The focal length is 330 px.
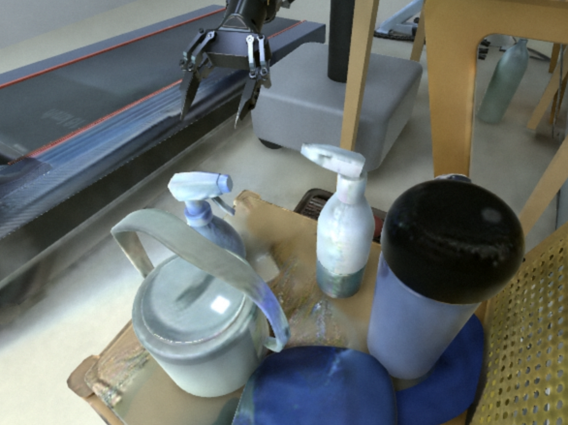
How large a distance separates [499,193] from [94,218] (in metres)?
1.28

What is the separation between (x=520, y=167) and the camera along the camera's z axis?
3.864 feet

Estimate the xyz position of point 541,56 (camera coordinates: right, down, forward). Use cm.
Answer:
(141.4, -85.7, 179.7)

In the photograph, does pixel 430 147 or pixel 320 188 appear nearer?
pixel 320 188

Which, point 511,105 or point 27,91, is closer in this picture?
point 27,91

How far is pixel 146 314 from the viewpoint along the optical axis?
1.037ft

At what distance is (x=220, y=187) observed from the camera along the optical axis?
0.36m

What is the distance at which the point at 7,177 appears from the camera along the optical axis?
0.79 meters

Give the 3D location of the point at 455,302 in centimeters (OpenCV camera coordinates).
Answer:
(12.2, 6.4, 23.3)

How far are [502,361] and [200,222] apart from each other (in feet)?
1.18

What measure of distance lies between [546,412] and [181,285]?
321 mm

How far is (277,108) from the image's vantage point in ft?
3.75

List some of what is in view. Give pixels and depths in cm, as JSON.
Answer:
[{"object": "spray bottle", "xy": [350, 228], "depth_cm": 35.2}, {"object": "kettle", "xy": [195, 287], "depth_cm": 33.4}, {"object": "big drinking jug", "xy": [450, 221], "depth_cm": 23.2}]

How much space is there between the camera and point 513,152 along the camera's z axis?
124.0cm

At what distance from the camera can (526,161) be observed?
1.20 m

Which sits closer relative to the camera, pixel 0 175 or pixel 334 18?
pixel 0 175

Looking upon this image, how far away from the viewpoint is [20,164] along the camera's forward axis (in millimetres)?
856

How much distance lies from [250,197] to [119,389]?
0.34 metres
